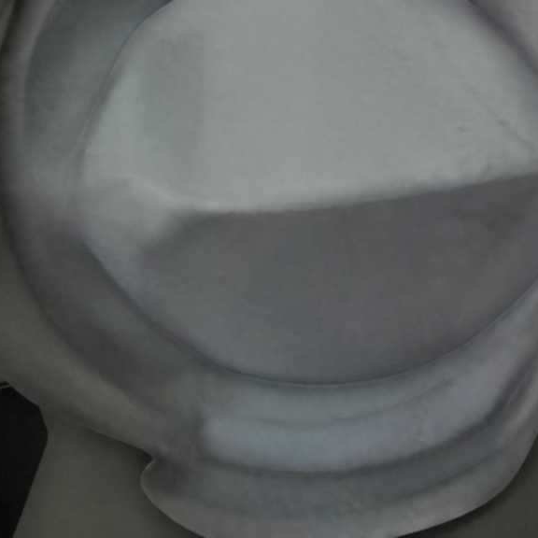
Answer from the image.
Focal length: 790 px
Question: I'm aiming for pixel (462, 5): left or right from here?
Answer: right

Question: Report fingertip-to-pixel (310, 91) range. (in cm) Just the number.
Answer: 4.2

